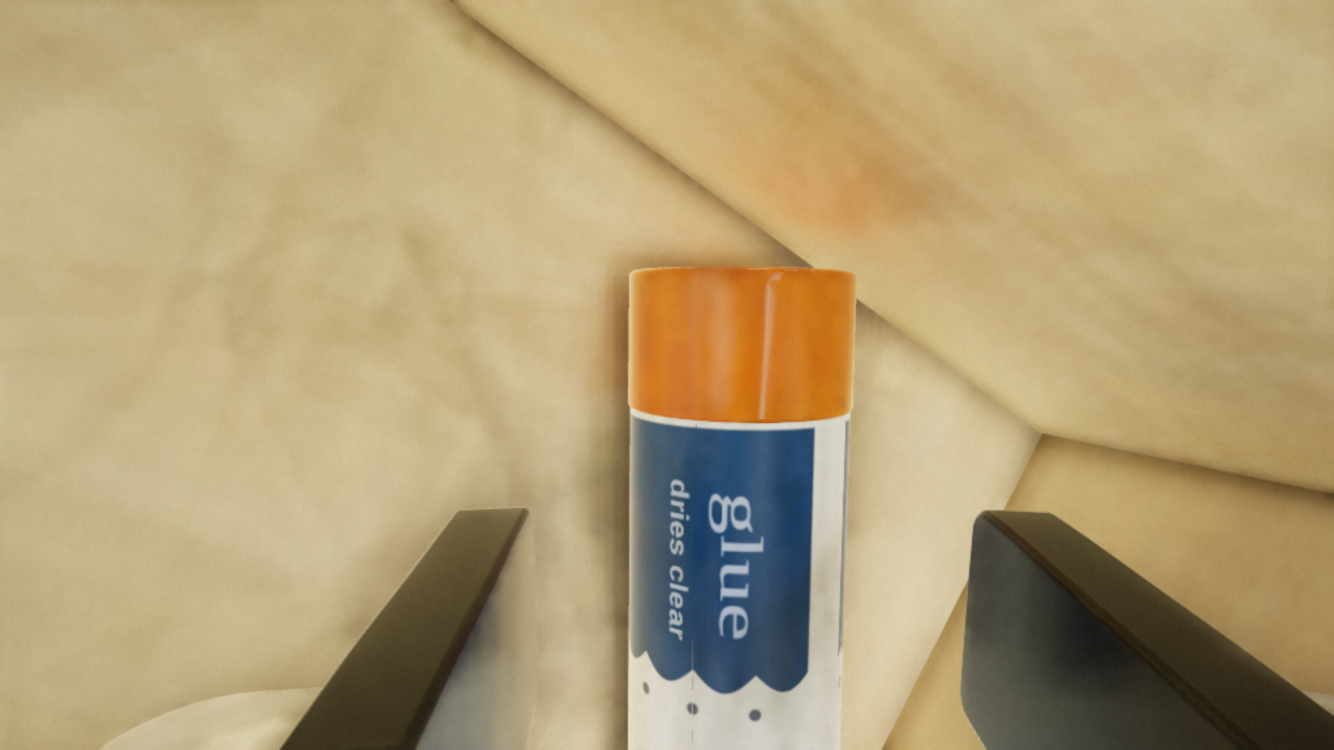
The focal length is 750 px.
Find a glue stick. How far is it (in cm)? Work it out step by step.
Location: (713, 568)
Endpoints: (629, 507), (848, 510)
Size in the image = √((848 - 629)² + (510 - 507)²) = 219 px
Real size ≈ 2.5 cm
Distance from the camera = focal length · real size / size in the image = 750 · 2.5 / 219 = 8.6 cm
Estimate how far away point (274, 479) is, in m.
0.088
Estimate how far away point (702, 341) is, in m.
0.079
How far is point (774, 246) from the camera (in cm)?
10.8
